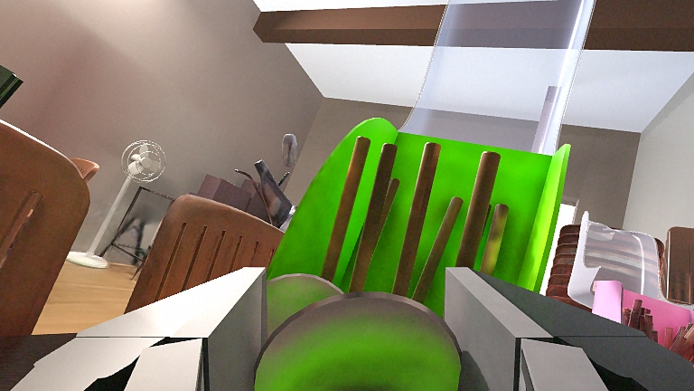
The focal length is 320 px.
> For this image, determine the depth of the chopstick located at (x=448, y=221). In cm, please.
Around 18.5 centimeters
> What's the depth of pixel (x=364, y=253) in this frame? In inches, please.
Around 5.6 inches
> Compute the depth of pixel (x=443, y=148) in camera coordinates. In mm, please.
Around 213 millimeters
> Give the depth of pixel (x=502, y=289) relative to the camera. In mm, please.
Around 72 millimeters
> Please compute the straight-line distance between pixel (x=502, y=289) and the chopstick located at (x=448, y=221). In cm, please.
Around 11.6 centimeters
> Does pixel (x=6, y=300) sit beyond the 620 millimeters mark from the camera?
No
